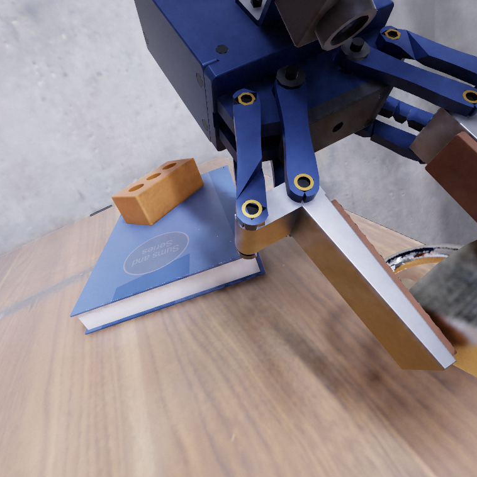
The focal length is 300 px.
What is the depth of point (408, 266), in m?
0.132
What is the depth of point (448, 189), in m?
0.118
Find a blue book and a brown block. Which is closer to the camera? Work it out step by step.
Blue book: pixel (162, 258), depth: about 27.4 cm
Brown block: pixel (137, 201), depth: about 33.0 cm
Depths: 27.4 < 33.0
Answer: blue book
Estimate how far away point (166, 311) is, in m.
0.250
